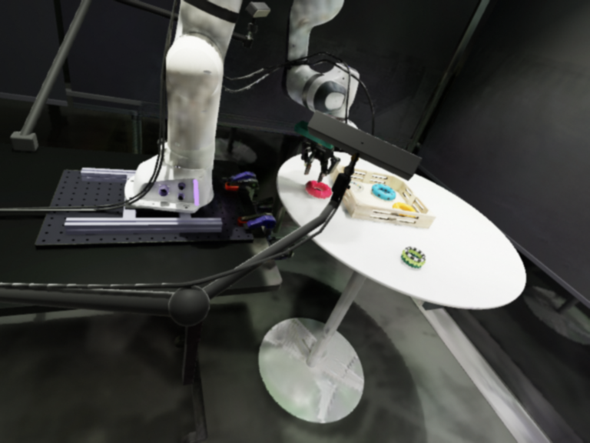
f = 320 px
Judging by eye, the blue donut toy seen at (386, 191) is 124.2 centimeters from the camera.
The direct distance between the red donut toy seen at (325, 194) and the blue donut toy seen at (386, 191) works out to 31.2 centimeters.
The camera sees the red donut toy seen at (325, 194) at a depth of 106.4 centimeters.
